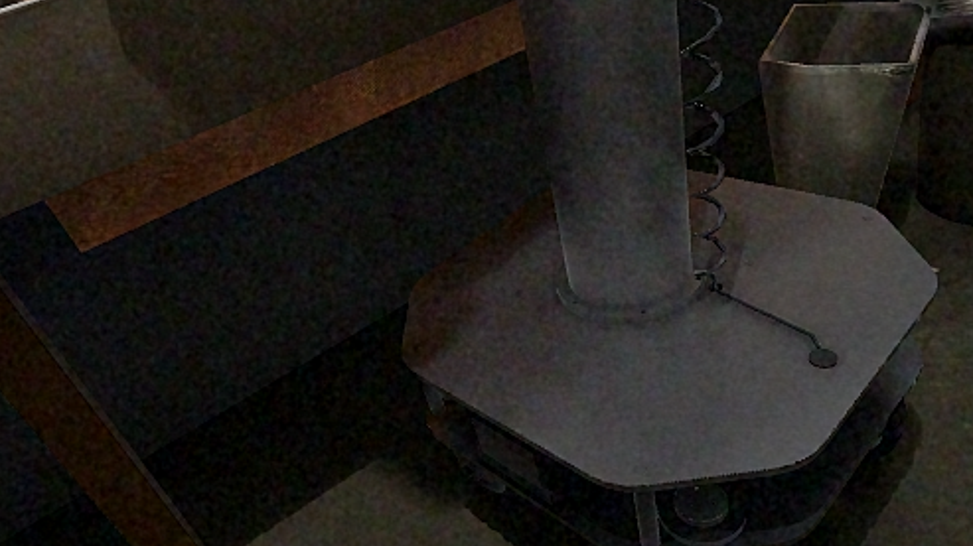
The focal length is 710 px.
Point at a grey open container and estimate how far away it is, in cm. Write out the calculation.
Location: (825, 75)
Endpoints: (760, 69), (903, 110)
Span in the image = √((903 − 760)² + (110 − 69)²) = 149 px
True span ≈ 23.7 cm
Distance from the camera = focal length × true span / span in the image = 710 × 23.7 / 149 = 112.9 cm
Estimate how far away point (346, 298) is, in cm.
157.0
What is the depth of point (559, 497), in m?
0.820
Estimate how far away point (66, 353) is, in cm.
127.2
